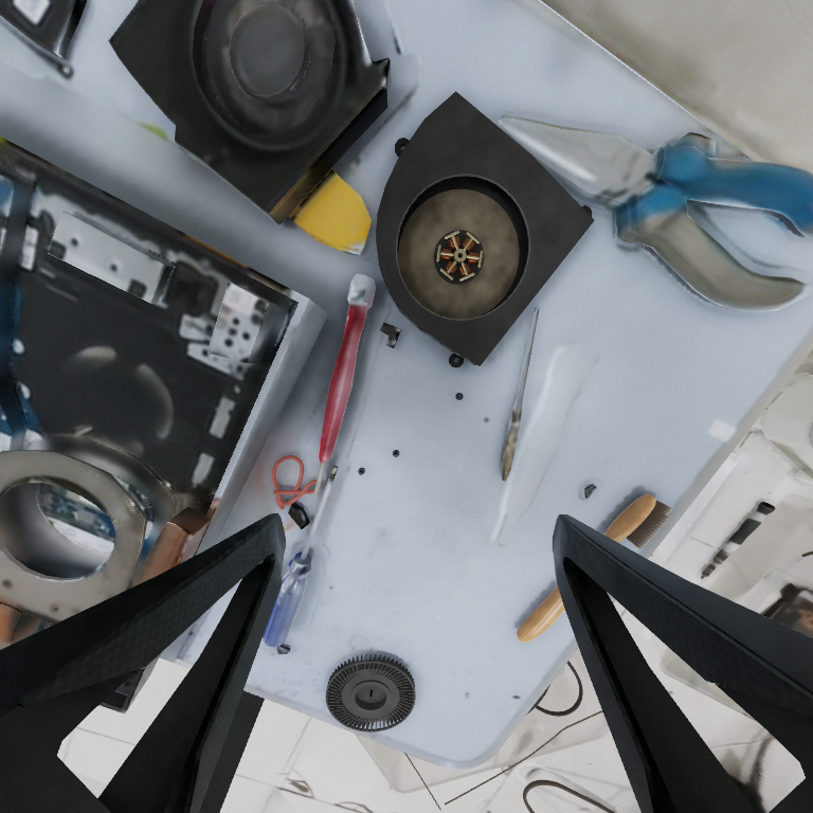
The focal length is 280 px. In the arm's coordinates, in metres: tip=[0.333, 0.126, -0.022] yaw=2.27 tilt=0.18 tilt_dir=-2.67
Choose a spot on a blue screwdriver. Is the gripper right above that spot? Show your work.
Blue screwdriver: at (287, 600)
Where the gripper would land: (409, 455)
Error right in the image ≈ -0.071 m
Error up in the image ≈ -0.080 m
Image right, in the arm's axes = (cos(yaw), sin(yaw)) = (cos(2.27), sin(2.27)) = (-0.644, 0.765)
Image up, in the arm's axes = (-sin(yaw), cos(yaw)) = (-0.765, -0.644)
Move = error right * image right + error up * image up = -0.071 * (-0.644, 0.765) + (-0.080) * (-0.765, -0.644) = (0.107, -0.003) m
New position = tip + move = (0.333, 0.126) + (0.107, -0.003) = (0.440, 0.123) m
Distance to move = sqrt(0.107^2 + (-0.003)^2) = 0.107 m
Lined up (within 0.02 m)? 0.107 >= 0.02, so no
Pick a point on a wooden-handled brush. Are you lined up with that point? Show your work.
Wooden-handled brush: at (640, 527)
Where the gripper would land: (409, 455)
Error right in the image ≈ 0.130 m
Error up in the image ≈ -0.041 m
Image right, in the arm's axes = (cos(yaw), sin(yaw)) = (cos(2.27), sin(2.27)) = (-0.644, 0.765)
Image up, in the arm's axes = (-sin(yaw), cos(yaw)) = (-0.765, -0.644)
Move = error right * image right + error up * image up = 0.130 * (-0.644, 0.765) + (-0.041) * (-0.765, -0.644) = (-0.052, 0.126) m
New position = tip + move = (0.333, 0.126) + (-0.052, 0.126) = (0.281, 0.252) m
Distance to move = sqrt((-0.052)^2 + 0.126^2) = 0.136 m
Lined up (within 0.02 m)? 0.136 >= 0.02, so no
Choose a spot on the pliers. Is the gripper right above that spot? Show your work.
Pliers: at (661, 192)
Where the gripper would land: (409, 455)
Error right in the image ≈ 0.113 m
Error up in the image ≈ 0.126 m
Image right, in the arm's axes = (cos(yaw), sin(yaw)) = (cos(2.27), sin(2.27)) = (-0.644, 0.765)
Image up, in the arm's axes = (-sin(yaw), cos(yaw)) = (-0.765, -0.644)
Move = error right * image right + error up * image up = 0.113 * (-0.644, 0.765) + 0.126 * (-0.765, -0.644) = (-0.169, 0.005) m
New position = tip + move = (0.333, 0.126) + (-0.169, 0.005) = (0.164, 0.131) m
Distance to move = sqrt((-0.169)^2 + 0.005^2) = 0.169 m
Lined up (within 0.02 m)? 0.169 >= 0.02, so no
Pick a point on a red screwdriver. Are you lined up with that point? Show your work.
Red screwdriver: at (333, 413)
Where the gripper would land: (409, 455)
Error right in the image ≈ -0.039 m
Error up in the image ≈ 0.027 m
Image right, in the arm's axes = (cos(yaw), sin(yaw)) = (cos(2.27), sin(2.27)) = (-0.644, 0.765)
Image up, in the arm's axes = (-sin(yaw), cos(yaw)) = (-0.765, -0.644)
Move = error right * image right + error up * image up = -0.039 * (-0.644, 0.765) + 0.027 * (-0.765, -0.644) = (0.004, -0.047) m
New position = tip + move = (0.333, 0.126) + (0.004, -0.047) = (0.337, 0.079) m
Distance to move = sqrt(0.004^2 + (-0.047)^2) = 0.047 m
Lined up (within 0.02 m)? 0.047 >= 0.02, so no
